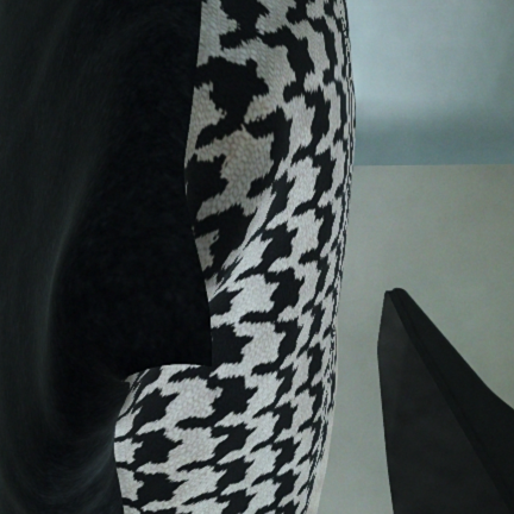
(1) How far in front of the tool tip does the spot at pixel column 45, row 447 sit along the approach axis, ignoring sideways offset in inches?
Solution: 0.3 inches
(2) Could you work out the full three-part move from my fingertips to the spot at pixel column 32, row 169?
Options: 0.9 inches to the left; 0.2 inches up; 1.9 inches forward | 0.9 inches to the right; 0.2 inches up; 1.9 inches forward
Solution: 0.9 inches to the left; 0.2 inches up; 1.9 inches forward
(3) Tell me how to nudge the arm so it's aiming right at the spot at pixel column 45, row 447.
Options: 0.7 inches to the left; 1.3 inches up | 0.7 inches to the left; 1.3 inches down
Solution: 0.7 inches to the left; 1.3 inches down
